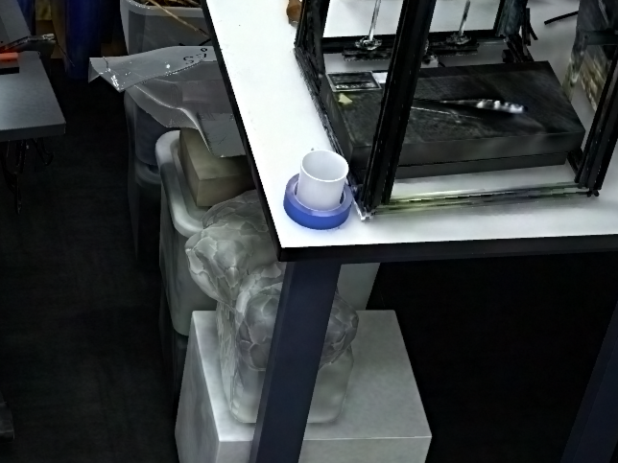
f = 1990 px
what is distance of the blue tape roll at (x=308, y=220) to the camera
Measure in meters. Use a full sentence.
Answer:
The distance from the camera to the blue tape roll at (x=308, y=220) is 2.95 metres.
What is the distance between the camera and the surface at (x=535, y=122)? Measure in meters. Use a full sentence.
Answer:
From the viewpoint of this photo, the surface at (x=535, y=122) is 3.11 metres away.
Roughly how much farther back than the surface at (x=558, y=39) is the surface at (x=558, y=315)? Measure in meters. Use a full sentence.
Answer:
The depth of the surface at (x=558, y=315) minus the depth of the surface at (x=558, y=39) comes out to 0.78 metres.
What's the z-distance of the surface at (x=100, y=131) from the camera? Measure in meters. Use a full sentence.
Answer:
The depth of the surface at (x=100, y=131) is 4.41 metres.
